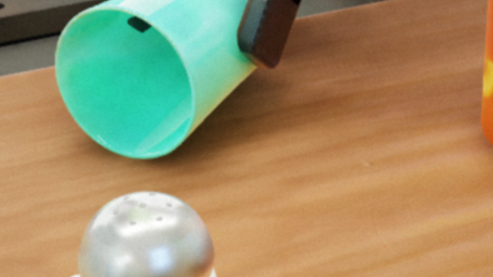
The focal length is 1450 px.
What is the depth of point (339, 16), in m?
0.525
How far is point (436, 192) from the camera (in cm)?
42.3
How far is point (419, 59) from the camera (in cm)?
49.6
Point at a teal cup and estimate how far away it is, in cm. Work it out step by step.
Pixel: (190, 10)
Endpoints: (67, 108), (236, 31)
Size in pixels = sqrt((236 - 67)^2 + (108 - 31)^2) = 186 px
Actual size ≈ 5.6 cm
Distance = focal length * actual size / size in pixels = 1450 * 5.6 / 186 = 43.7 cm
